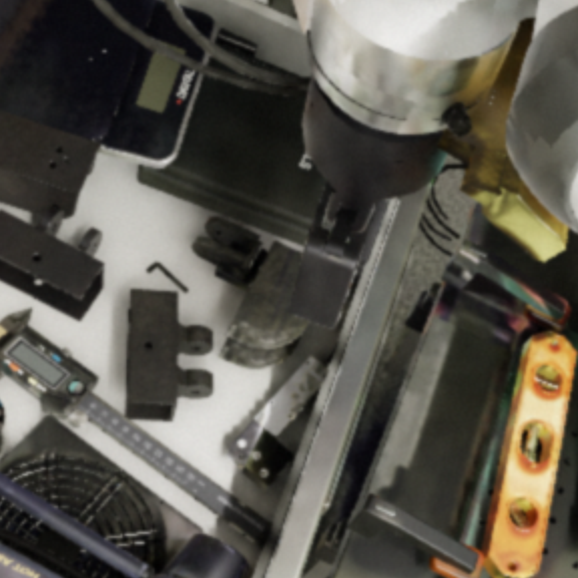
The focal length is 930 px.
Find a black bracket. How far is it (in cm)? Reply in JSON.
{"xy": [7, 237], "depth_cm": 59.6}
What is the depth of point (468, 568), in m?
0.640
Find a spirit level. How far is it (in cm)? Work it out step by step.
Pixel: (520, 560)
Edges: (502, 452), (557, 462)
Span in pixels = √((557 - 502)² + (462 - 452)²) = 56 px
True span ≈ 4.3 cm
Distance from the camera = focal length × true span / span in pixels = 930 × 4.3 / 56 = 71.4 cm
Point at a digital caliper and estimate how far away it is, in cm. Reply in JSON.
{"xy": [45, 372], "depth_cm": 58.9}
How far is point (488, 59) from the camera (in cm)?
38.2
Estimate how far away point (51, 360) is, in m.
0.593
